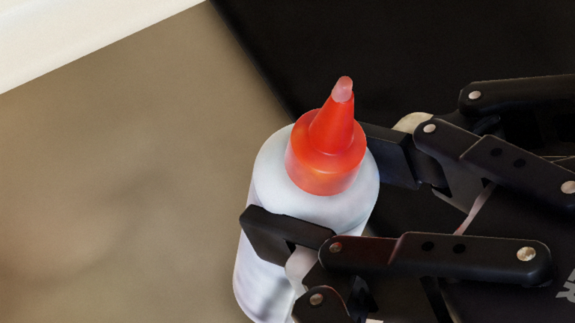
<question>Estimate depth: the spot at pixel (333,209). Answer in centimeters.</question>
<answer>29.6 cm</answer>
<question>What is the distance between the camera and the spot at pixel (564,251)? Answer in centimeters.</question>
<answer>24.8 cm</answer>
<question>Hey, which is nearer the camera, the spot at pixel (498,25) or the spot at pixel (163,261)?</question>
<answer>the spot at pixel (163,261)</answer>
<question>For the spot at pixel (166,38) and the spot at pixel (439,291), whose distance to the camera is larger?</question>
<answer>the spot at pixel (166,38)</answer>
